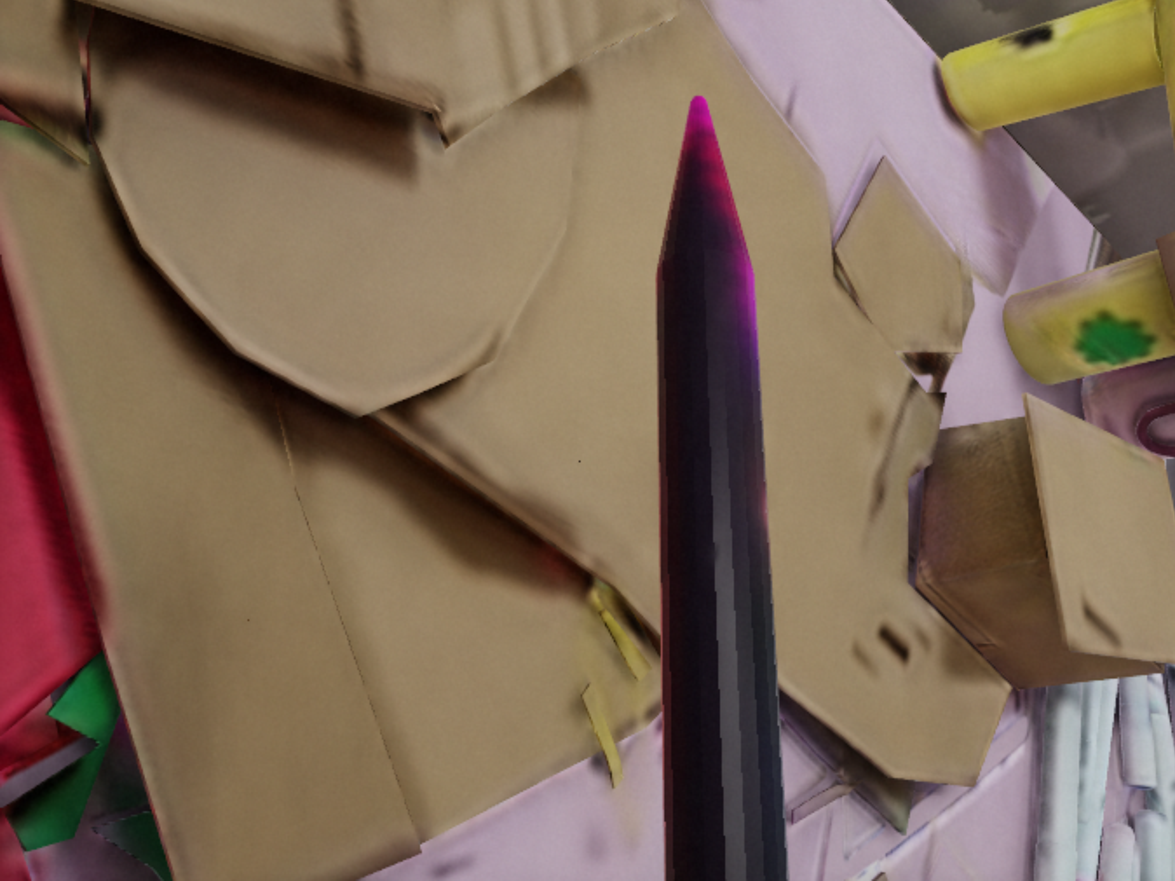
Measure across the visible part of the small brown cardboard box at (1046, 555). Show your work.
Actual size ≈ 12.1 cm
Edges: (1019, 417), (1072, 683)
Size in the image = sqrt((1072 - 1019)^2 + (683 - 417)^2) = 271 px
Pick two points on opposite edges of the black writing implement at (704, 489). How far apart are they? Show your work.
Actual size ≈ 1.1 cm
Edges: (659, 491), (766, 487)
Size in the image = sqrt((766 - 659)^2 + (491 - 487)^2) = 107 px
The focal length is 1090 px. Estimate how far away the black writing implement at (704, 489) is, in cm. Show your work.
Depth = focal length * actual size / size in the image = 1090 * 1.1 / 107 = 11.2 cm
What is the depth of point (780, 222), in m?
0.46
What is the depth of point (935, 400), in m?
0.50
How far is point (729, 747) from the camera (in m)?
0.10
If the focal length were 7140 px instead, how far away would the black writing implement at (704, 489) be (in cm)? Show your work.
Depth = focal length * actual size / size in the image = 7140 * 1.1 / 107 = 73.4 cm
